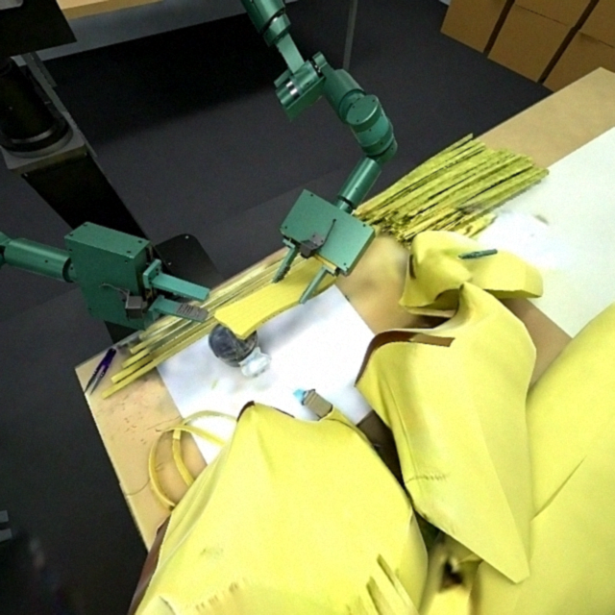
proximity winner the yellow bag seen at (272, 493) vs the spot at pixel (261, 212): yellow bag seen at (272, 493)
the spot at pixel (548, 476) z distance from camera (centimetres): 44.5
deeper of the spot at pixel (574, 100) and the spot at pixel (75, 299): spot at pixel (75, 299)
the yellow bag seen at (272, 493) to the spot at pixel (169, 480) straight line (centimetres): 30.6
the spot at pixel (118, 274) / the spot at pixel (574, 100) distance (centimetres): 184.9
the spot at pixel (118, 274) range from camera (centimetres): 39.8
